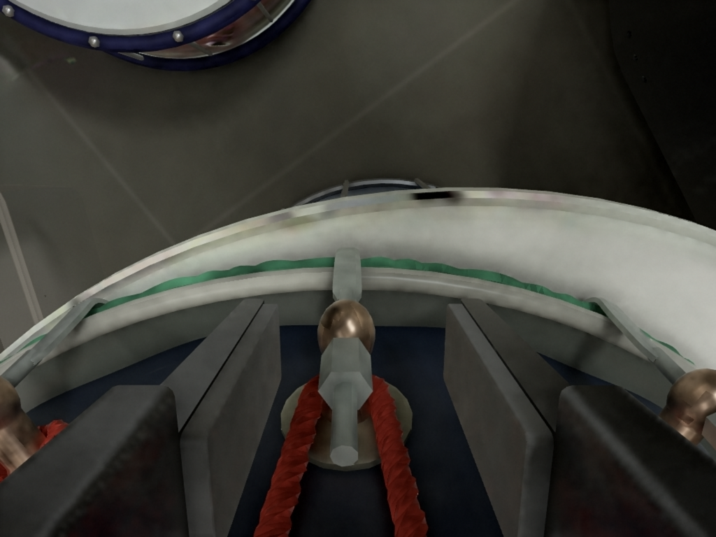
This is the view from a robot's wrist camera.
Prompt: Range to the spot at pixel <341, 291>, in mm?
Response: 122 millimeters

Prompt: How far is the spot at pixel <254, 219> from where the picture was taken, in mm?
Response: 162 millimeters

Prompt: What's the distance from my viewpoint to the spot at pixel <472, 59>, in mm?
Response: 590 millimeters

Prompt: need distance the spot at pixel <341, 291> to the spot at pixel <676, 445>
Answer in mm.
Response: 89 millimeters

